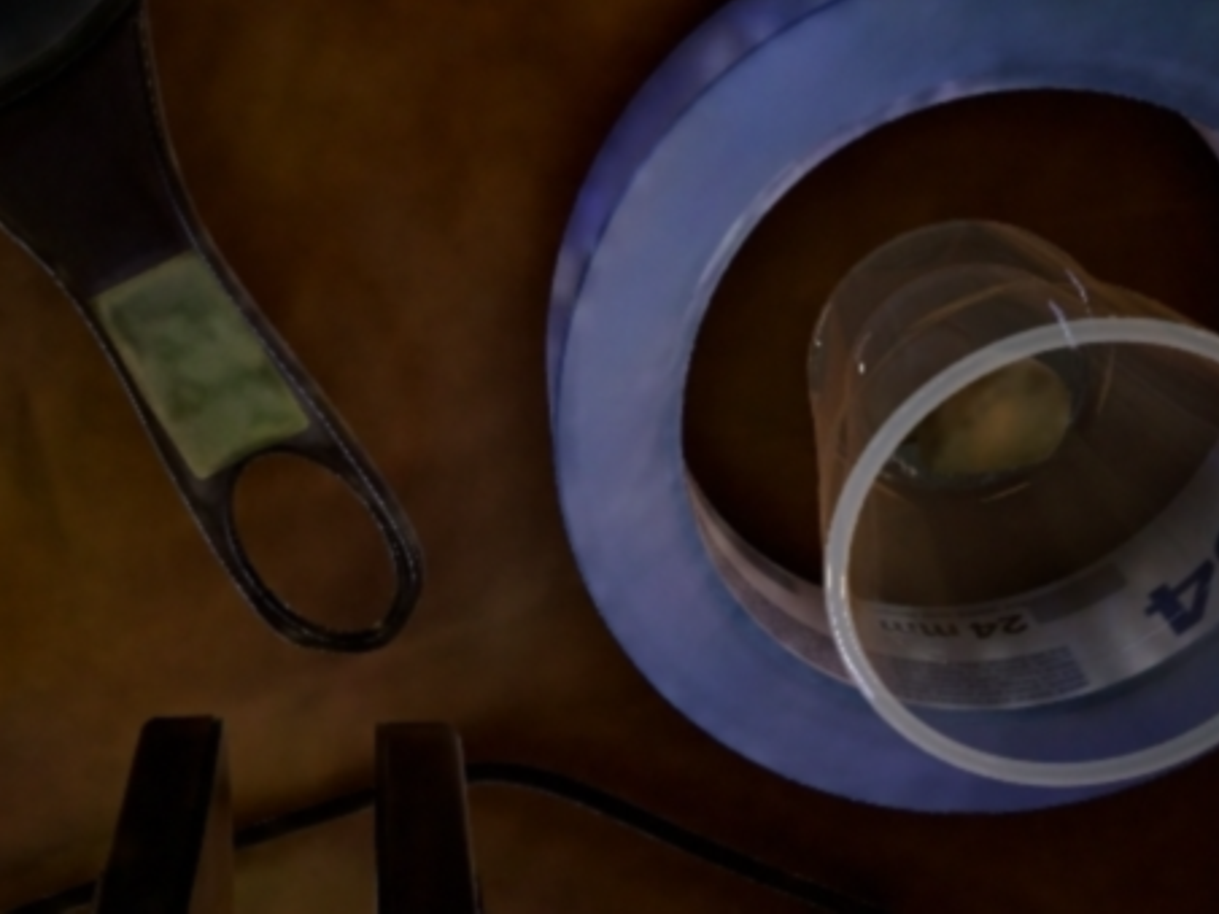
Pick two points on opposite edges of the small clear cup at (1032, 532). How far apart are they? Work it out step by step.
Real size ≈ 6.2 cm
Endpoints: (1032, 234), (1032, 783)
Size in pixels = 783 - 234 = 549 px
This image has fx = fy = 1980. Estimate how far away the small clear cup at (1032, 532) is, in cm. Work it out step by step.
Distance = focal length · real size / size in pixels = 1980 · 6.2 / 549 = 22.4 cm
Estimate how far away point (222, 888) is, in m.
0.162
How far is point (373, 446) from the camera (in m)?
0.266
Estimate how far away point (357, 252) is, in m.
0.255
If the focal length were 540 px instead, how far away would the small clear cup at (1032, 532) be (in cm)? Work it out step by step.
Distance = focal length · real size / size in pixels = 540 · 6.2 / 549 = 6.1 cm
